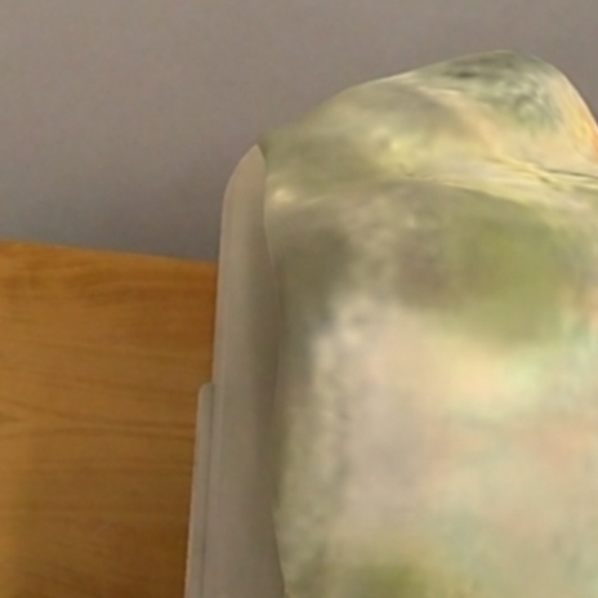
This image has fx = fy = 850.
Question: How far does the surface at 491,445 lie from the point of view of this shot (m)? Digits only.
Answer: 0.119

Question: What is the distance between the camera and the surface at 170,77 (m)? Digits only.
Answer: 0.273

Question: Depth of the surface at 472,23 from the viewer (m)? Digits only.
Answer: 0.261

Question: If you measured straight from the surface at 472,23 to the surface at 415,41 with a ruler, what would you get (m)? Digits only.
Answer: 0.017

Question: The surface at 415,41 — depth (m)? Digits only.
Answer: 0.266

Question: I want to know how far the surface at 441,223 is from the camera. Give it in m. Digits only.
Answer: 0.124

